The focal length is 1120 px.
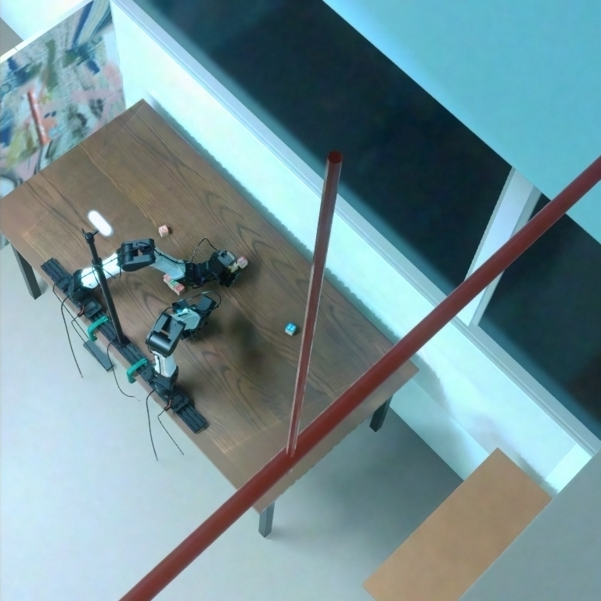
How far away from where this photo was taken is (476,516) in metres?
4.02

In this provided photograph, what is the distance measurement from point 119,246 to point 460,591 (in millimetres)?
1825

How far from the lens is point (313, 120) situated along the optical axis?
12.769 ft

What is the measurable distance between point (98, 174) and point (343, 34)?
1.52m

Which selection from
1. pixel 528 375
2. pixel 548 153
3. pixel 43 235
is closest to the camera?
pixel 548 153

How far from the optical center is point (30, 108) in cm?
456.9

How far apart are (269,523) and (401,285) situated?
3.783 feet

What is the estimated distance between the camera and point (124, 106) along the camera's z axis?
5.10m

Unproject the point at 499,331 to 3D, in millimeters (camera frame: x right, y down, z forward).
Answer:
(677, 105, 3823)

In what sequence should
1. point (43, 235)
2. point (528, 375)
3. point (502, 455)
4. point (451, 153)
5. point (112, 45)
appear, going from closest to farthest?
point (451, 153)
point (528, 375)
point (502, 455)
point (43, 235)
point (112, 45)

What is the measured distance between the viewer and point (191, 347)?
423.1 centimetres

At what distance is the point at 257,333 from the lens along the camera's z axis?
426.8 cm

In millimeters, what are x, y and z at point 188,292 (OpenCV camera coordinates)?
(-429, -32, 4327)

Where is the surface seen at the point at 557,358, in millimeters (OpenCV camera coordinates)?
(831, 188, 3633)

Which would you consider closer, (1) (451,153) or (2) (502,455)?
(1) (451,153)

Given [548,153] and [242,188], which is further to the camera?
[242,188]

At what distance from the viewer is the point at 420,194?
364.1 cm

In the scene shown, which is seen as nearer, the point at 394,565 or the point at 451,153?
the point at 451,153

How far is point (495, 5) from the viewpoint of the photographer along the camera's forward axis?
105.56 inches

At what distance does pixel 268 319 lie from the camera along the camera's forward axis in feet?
14.09

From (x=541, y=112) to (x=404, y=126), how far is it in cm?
70.6

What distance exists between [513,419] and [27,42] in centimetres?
229.8

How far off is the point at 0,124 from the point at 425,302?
185.8 cm
